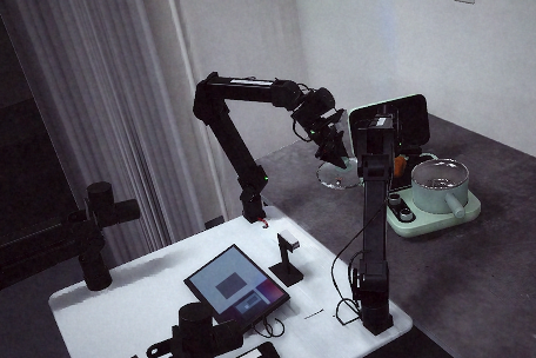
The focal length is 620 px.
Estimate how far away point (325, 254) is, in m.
1.714
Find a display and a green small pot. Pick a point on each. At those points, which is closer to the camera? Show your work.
Display: pixel (227, 289), depth ≈ 157.6 cm
Green small pot: pixel (443, 167), depth ≈ 179.7 cm
Comparison: 157.6 < 179.7
Answer: display
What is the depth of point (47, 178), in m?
2.956
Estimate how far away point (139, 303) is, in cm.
161.6
